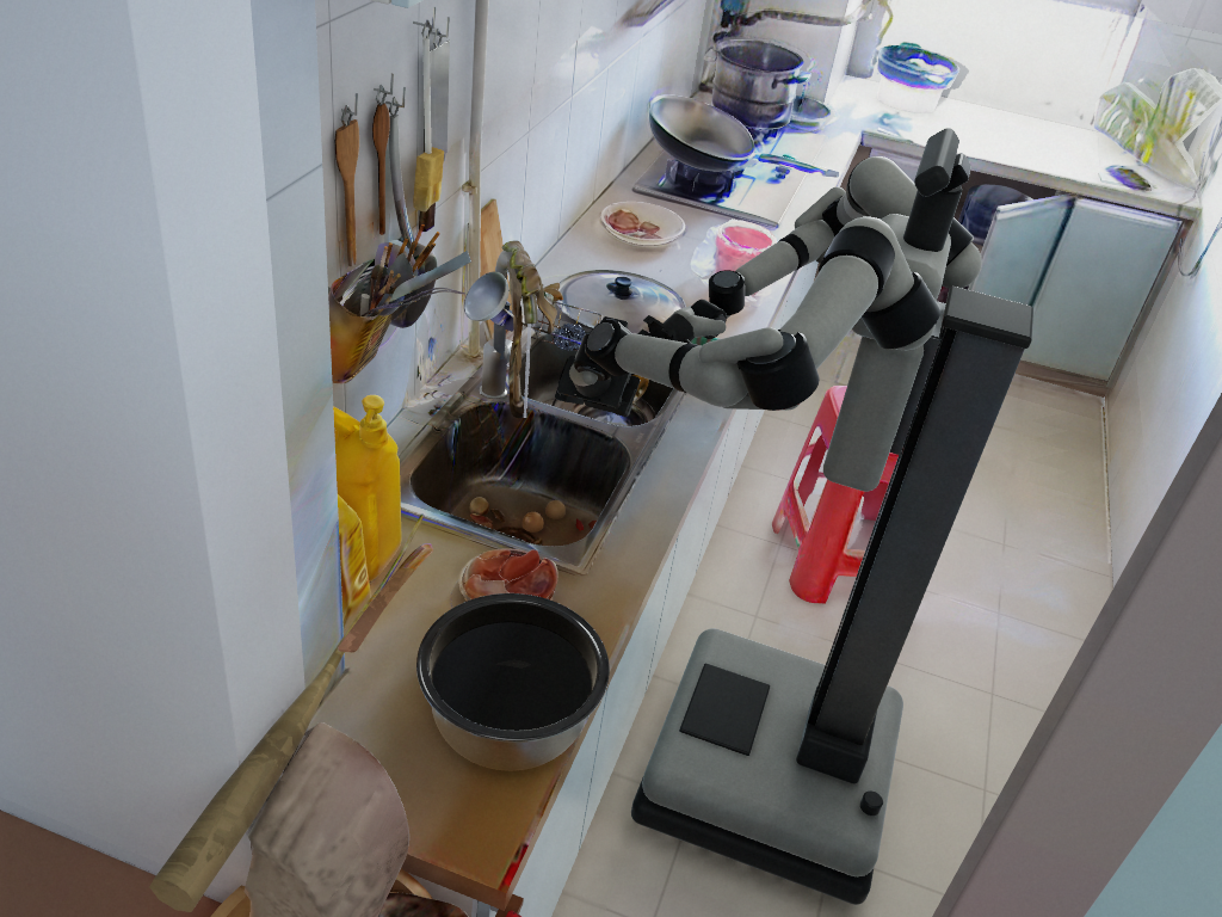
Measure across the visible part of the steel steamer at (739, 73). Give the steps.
True size: about 29.5 cm
Edges: (704, 57), (794, 100)
Size in the image = sqrt((794 - 704)^2 + (100 - 57)^2) = 100 px
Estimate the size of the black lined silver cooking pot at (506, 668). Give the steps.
True size: about 25.4 cm
Edges: (433, 713), (601, 641)
Size in the image = sqrt((601 - 433)^2 + (713 - 641)^2) = 183 px
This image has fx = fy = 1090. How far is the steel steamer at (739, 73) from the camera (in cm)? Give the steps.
Distance from the camera = focal length * true size / size in the image = 1090 * 29.5 / 100 = 321.6 cm
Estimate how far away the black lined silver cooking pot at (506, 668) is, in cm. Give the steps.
Distance from the camera = focal length * true size / size in the image = 1090 * 25.4 / 183 = 151.3 cm
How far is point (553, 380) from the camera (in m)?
2.414
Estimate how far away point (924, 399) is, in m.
1.695
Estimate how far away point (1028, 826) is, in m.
0.705
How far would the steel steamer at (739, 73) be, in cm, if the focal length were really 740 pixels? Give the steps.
Distance from the camera = focal length * true size / size in the image = 740 * 29.5 / 100 = 218.3 cm
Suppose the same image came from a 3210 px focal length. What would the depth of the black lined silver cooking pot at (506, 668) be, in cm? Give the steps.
Distance from the camera = focal length * true size / size in the image = 3210 * 25.4 / 183 = 445.5 cm
